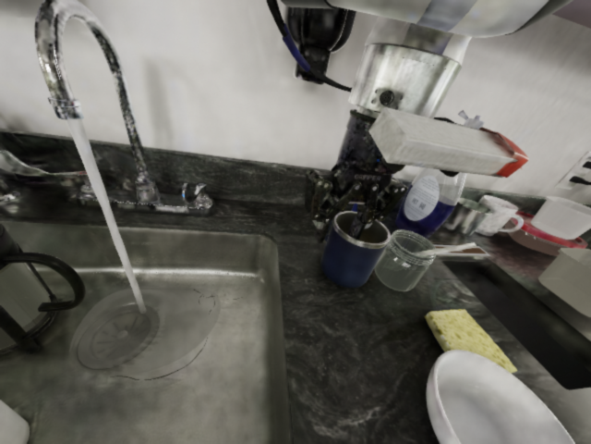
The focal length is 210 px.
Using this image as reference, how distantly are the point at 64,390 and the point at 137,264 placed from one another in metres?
0.212

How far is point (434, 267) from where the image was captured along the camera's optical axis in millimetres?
431

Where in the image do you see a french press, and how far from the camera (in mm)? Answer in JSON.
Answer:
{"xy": [28, 314], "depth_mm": 310}

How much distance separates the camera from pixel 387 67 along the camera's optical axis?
173 millimetres

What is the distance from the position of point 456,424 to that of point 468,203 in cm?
56.0

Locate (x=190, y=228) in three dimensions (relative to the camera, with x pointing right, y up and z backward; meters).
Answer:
(-0.208, -0.014, -0.411)

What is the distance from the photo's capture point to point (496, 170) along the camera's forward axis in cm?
17.6

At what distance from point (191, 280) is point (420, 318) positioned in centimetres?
45.3

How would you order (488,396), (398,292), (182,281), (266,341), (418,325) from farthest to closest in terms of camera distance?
(182,281)
(266,341)
(398,292)
(418,325)
(488,396)

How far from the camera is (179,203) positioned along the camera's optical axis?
16.82 inches

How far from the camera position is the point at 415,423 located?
21.4 cm

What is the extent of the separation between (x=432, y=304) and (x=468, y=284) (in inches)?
16.67

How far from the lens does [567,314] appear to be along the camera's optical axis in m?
0.383

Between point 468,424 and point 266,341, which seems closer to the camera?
point 468,424

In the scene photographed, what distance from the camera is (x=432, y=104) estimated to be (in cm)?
18.3

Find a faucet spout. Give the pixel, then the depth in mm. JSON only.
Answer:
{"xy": [51, 24], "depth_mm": 192}

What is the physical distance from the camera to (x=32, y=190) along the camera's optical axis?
417 millimetres

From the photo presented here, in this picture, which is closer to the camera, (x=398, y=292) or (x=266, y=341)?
(x=398, y=292)

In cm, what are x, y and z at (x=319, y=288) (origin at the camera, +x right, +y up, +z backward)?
(3.8, -10.7, -33.7)
